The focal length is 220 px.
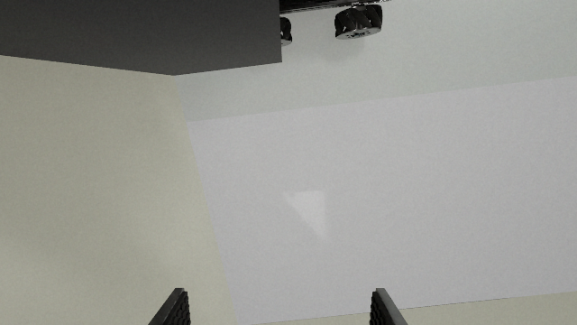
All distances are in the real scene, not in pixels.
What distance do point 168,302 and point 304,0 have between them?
0.94 metres

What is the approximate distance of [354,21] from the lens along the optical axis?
856mm

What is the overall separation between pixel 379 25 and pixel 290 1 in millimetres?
338

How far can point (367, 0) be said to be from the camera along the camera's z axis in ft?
2.60

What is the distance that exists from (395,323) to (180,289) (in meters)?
0.10

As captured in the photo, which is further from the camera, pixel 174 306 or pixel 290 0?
pixel 290 0

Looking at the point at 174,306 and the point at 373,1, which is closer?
the point at 174,306

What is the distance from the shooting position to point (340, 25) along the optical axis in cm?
86.6

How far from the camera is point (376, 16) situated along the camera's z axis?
2.655 ft

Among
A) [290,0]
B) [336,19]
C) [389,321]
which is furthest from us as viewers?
[336,19]

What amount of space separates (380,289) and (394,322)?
19mm

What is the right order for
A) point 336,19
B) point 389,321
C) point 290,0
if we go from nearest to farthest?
point 389,321 → point 290,0 → point 336,19

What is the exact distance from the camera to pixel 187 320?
0.376ft

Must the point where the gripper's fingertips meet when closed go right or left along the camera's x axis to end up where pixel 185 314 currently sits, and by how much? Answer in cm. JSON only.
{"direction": "left", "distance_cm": 4.6}

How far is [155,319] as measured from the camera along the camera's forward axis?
97 mm

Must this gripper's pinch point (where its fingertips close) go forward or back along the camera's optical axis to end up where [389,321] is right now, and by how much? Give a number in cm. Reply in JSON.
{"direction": "back", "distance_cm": 3.6}

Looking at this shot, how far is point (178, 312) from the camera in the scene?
0.10 metres

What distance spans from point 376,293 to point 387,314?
0.47 inches

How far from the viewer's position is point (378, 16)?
814 mm

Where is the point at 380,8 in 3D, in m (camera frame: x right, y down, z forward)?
(0.335, -0.563, 0.818)

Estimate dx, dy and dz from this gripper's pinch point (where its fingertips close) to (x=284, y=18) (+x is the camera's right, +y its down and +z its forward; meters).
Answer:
(-0.010, -0.603, 0.692)

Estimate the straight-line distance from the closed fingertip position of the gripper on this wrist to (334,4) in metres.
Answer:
0.93

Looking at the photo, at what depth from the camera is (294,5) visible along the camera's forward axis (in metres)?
0.79

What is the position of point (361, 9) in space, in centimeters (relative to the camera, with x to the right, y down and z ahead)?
(26.9, -56.6, 82.7)

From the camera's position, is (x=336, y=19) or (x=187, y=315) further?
(x=336, y=19)

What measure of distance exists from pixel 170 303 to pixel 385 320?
9.8cm

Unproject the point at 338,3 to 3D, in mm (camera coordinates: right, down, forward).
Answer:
(177, -564, 791)
